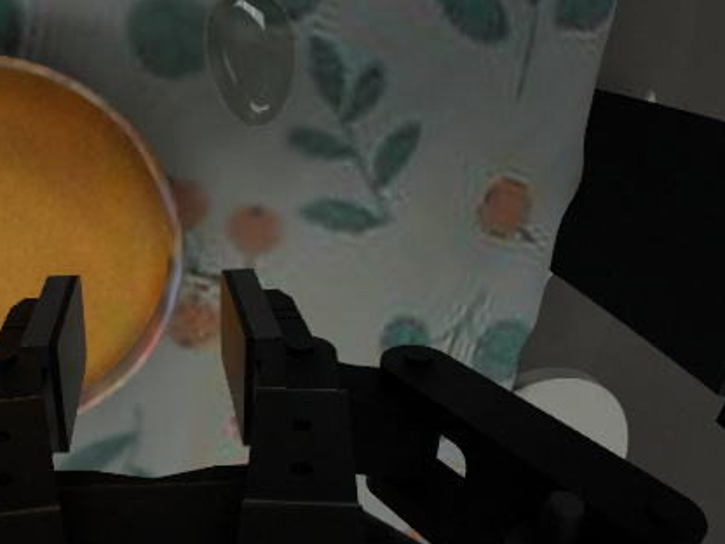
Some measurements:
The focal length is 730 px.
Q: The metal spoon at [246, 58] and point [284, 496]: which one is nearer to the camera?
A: point [284, 496]
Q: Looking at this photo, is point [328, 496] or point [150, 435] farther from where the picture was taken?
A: point [150, 435]
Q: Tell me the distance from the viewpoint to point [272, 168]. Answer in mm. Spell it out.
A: two hundred fifty-six millimetres
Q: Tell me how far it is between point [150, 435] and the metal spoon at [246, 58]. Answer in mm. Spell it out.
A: one hundred fifty-two millimetres
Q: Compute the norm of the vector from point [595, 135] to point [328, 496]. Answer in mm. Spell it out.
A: four hundred ninety-eight millimetres
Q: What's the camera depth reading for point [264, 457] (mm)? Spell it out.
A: eighty millimetres
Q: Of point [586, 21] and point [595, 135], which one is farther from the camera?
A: point [595, 135]
